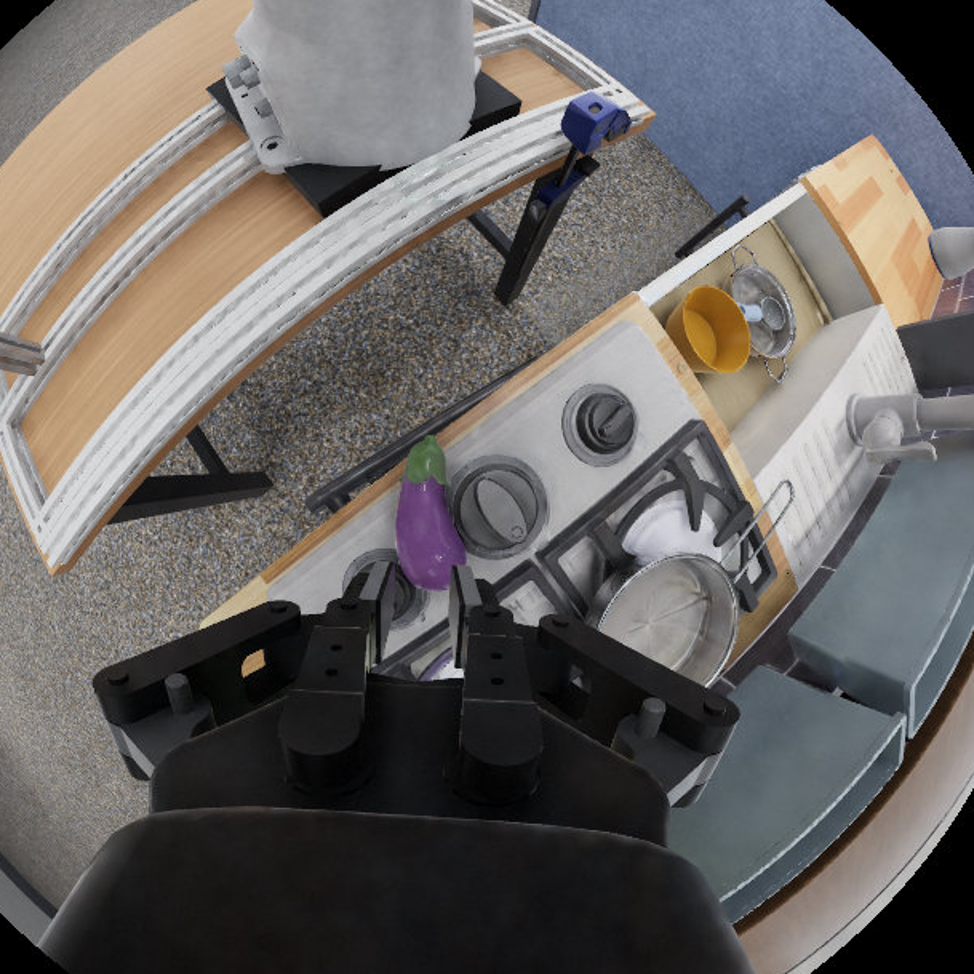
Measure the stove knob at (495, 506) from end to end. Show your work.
True size ≈ 4.7 cm
Edge pixels: (495, 464), (495, 551)
Apparent size = 551 - 464 = 87 px
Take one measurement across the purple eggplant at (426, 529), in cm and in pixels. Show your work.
True size ≈ 7.2 cm
Edge pixels: (409, 451), (440, 591)
Apparent size = sqrt((440 - 409)^2 + (591 - 451)^2) = 143 px
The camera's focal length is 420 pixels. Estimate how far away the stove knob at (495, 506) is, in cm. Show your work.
Depth = focal length * true size / apparent size = 420 * 4.7 / 87 = 22.7 cm
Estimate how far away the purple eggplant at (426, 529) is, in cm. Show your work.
Depth = focal length * true size / apparent size = 420 * 7.2 / 143 = 21.1 cm
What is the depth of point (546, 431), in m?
0.23
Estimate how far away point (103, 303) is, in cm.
23.1
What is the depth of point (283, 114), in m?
0.17
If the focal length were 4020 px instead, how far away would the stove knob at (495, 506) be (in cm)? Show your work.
Depth = focal length * true size / apparent size = 4020 * 4.7 / 87 = 217.2 cm
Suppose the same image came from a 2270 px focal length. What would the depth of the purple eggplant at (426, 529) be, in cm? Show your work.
Depth = focal length * true size / apparent size = 2270 * 7.2 / 143 = 114.3 cm
